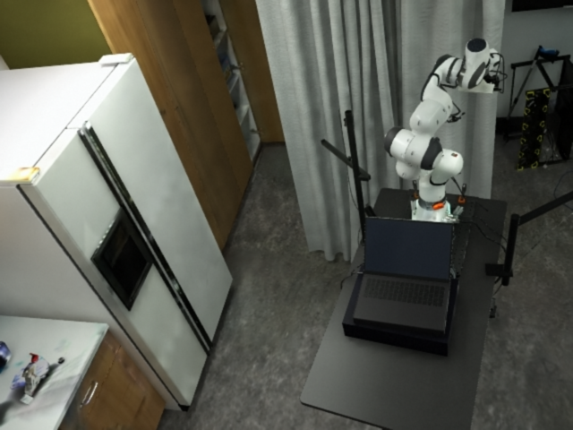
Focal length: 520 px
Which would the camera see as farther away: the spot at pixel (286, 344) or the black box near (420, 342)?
the spot at pixel (286, 344)

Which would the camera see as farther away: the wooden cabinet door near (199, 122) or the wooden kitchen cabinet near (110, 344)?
the wooden cabinet door

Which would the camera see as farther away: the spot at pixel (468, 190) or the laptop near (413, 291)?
the spot at pixel (468, 190)

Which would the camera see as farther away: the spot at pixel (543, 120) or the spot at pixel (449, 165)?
the spot at pixel (543, 120)

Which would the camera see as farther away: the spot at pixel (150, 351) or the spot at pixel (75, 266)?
the spot at pixel (150, 351)

